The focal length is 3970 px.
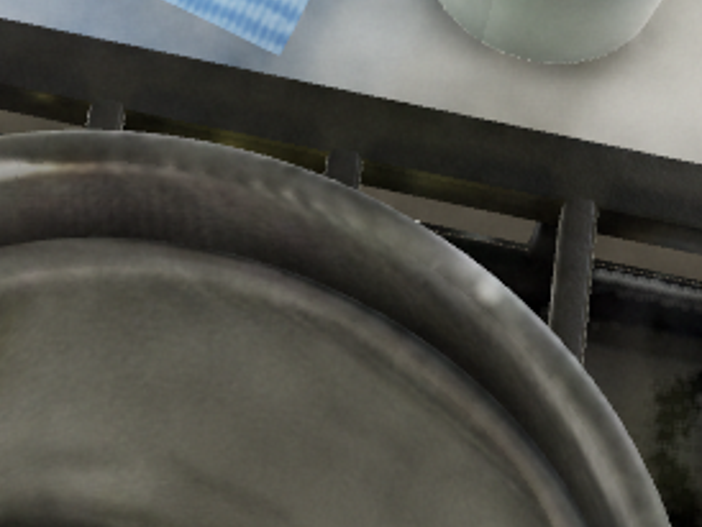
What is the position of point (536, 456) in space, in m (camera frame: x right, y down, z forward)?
(0.033, 0.034, 0.704)

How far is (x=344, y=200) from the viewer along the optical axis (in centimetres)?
70.6

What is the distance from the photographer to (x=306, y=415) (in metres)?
0.731

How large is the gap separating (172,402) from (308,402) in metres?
0.027

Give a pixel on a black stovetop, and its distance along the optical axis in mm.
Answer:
[531, 175], 839 mm

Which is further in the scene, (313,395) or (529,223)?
(529,223)

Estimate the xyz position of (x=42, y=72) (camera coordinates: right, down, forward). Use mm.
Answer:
(-65, -40, 831)

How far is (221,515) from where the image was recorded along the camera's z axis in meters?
0.757

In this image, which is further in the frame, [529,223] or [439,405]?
[529,223]

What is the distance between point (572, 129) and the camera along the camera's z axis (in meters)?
0.890

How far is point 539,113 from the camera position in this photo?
2.922 feet

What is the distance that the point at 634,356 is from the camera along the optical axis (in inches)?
34.10

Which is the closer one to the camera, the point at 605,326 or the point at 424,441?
the point at 424,441

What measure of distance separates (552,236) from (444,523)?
0.148m

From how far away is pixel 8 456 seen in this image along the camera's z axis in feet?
2.437

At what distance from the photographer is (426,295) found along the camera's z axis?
708mm

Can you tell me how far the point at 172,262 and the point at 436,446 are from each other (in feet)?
0.191

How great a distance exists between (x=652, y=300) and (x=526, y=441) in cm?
17.0
